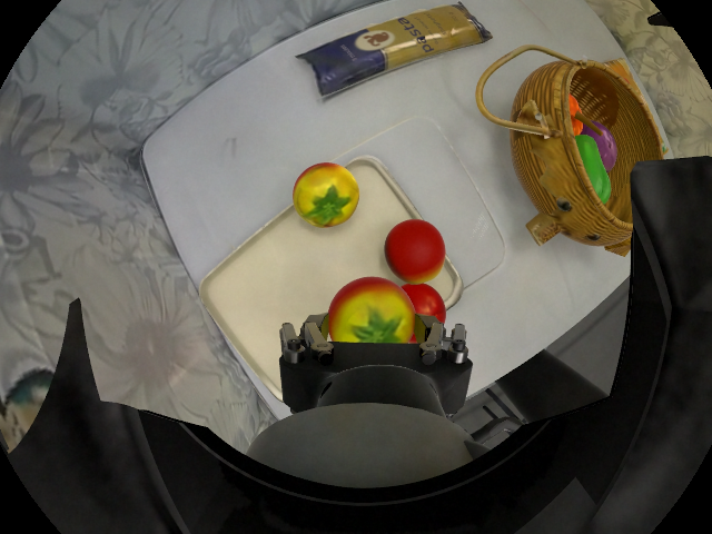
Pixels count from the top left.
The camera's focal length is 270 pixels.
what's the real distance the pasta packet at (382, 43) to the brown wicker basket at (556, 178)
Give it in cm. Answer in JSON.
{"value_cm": 27.7}
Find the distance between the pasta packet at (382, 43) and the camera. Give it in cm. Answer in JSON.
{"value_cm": 28.1}
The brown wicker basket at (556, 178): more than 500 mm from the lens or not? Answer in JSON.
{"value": false}
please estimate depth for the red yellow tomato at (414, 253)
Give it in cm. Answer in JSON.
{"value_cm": 26.3}
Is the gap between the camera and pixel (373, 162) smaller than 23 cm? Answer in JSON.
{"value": false}
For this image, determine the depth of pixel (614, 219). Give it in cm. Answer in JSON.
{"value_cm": 19.1}
